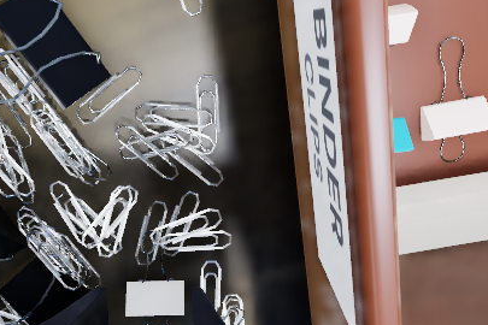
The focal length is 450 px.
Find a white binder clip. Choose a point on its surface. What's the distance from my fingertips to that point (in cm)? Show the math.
Where the fingertips would meet: pixel (149, 303), depth ≈ 15.0 cm
White binder clip: pixel (152, 301), depth ≈ 15.3 cm
Ahead = object depth − fingertip depth = 15.3 − 15.0 = 0.3 cm
Right of the fingertips ≈ 0.0 cm
Down from the fingertips ≈ 0.1 cm
Total distance = √(ahead² + right² + down²) = √(0.3² + 0.0² + 0.1²) = 0.3 cm
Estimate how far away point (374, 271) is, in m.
0.060
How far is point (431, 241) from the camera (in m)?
0.134
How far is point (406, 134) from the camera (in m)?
0.140
